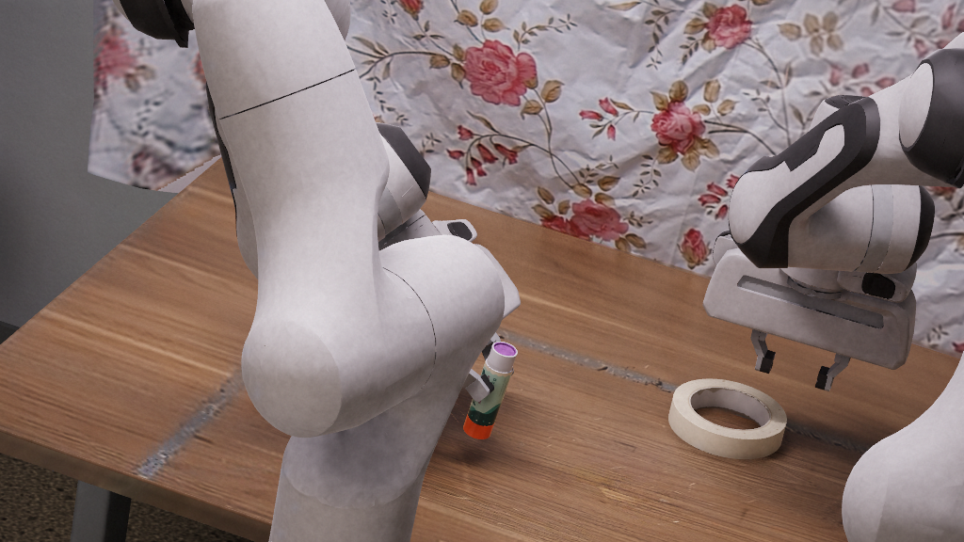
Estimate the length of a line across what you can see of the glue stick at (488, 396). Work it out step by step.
Real size ~ 9.8 cm
Opposite edges: (474, 438), (507, 342)
Apparent size = sqrt((507 - 474)**2 + (438 - 342)**2) = 102 px
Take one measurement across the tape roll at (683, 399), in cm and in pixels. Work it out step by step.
Real size ~ 11.3 cm
Opposite edges: (671, 405), (783, 433)
Apparent size = sqrt((783 - 671)**2 + (433 - 405)**2) = 115 px
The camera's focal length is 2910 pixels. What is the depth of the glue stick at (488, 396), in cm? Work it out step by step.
Distance from the camera = focal length * real size / apparent size = 2910 * 9.8 / 102 = 279.6 cm
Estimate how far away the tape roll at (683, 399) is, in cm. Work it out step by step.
Distance from the camera = focal length * real size / apparent size = 2910 * 11.3 / 115 = 285.9 cm
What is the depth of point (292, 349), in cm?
210.9
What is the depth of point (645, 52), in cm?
304.9
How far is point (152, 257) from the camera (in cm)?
297.8
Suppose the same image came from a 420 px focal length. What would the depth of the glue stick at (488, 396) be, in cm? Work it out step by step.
Distance from the camera = focal length * real size / apparent size = 420 * 9.8 / 102 = 40.4 cm
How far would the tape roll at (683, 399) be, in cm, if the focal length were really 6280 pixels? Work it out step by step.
Distance from the camera = focal length * real size / apparent size = 6280 * 11.3 / 115 = 617.1 cm
